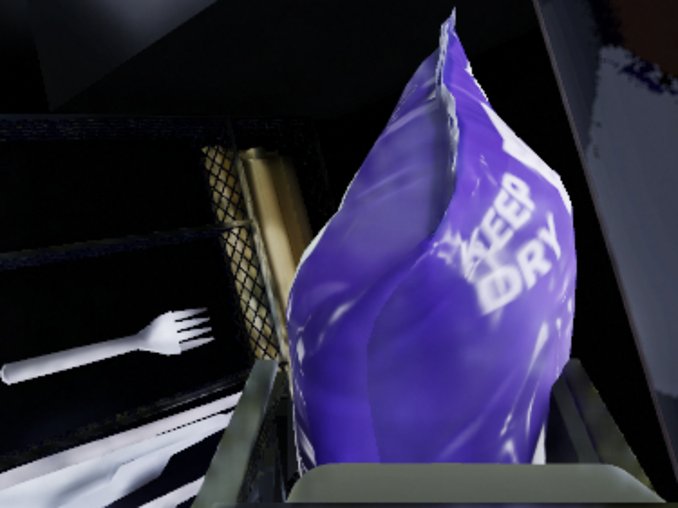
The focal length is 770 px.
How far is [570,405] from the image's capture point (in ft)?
0.41

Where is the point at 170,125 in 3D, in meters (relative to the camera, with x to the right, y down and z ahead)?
(-0.103, -0.081, 0.479)

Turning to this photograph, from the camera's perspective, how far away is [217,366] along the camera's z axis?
49.5cm

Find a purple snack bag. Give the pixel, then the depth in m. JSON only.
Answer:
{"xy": [460, 275], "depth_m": 0.099}

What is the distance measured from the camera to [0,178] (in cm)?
41.9

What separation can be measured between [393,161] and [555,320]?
38 mm

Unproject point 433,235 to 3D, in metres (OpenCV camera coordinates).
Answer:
(0.011, -0.002, 0.084)

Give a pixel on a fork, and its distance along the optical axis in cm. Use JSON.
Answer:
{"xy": [160, 338], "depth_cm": 46.6}

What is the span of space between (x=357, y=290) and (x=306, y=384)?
22mm

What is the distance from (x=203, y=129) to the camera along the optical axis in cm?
50.4

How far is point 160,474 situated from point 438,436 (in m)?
0.36

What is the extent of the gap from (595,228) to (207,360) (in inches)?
10.62

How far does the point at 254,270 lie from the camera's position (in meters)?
0.51

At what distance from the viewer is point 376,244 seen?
0.326 ft

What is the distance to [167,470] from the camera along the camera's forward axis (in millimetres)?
454

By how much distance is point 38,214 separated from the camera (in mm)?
430
